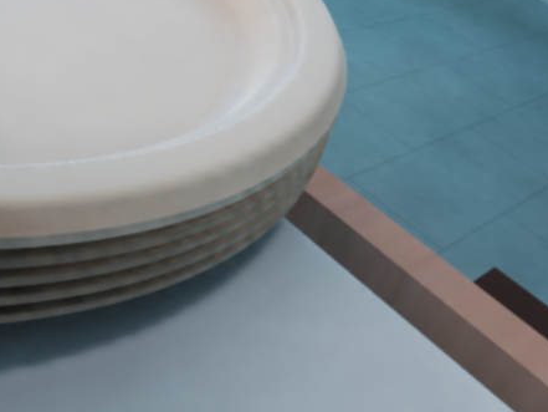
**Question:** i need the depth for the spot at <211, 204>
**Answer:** 0.128 m

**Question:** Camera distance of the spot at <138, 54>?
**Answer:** 0.193 m

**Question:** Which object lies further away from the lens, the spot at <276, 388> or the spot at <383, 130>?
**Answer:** the spot at <383, 130>

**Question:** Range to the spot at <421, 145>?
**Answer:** 2.081 m

